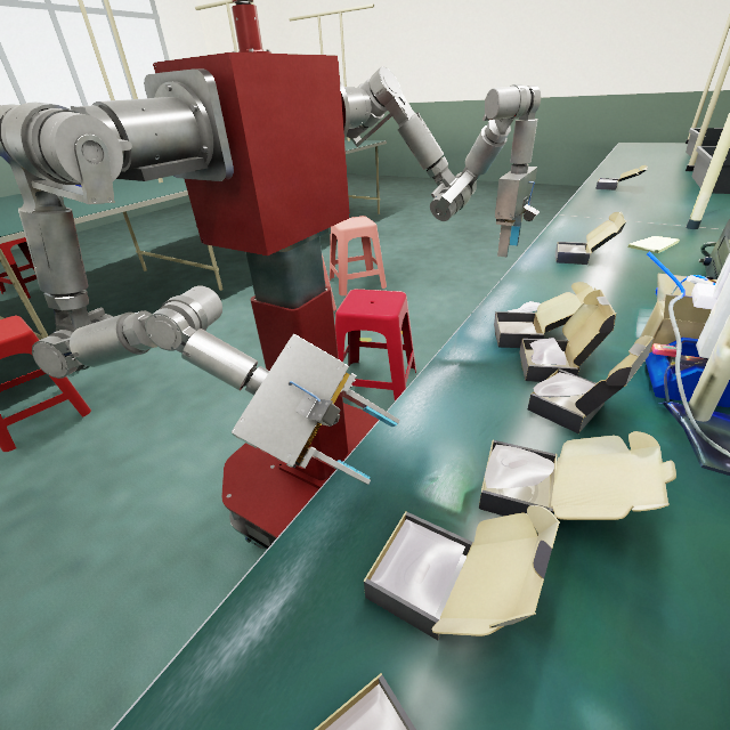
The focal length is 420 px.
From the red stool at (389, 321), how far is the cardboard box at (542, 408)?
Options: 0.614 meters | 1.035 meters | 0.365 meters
1.035 meters
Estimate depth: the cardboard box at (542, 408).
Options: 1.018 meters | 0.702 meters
0.702 meters
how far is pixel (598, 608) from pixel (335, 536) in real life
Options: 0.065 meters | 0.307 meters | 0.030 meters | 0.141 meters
0.307 meters
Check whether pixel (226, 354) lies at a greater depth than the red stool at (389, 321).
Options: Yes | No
No
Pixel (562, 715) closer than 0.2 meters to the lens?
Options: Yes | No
No
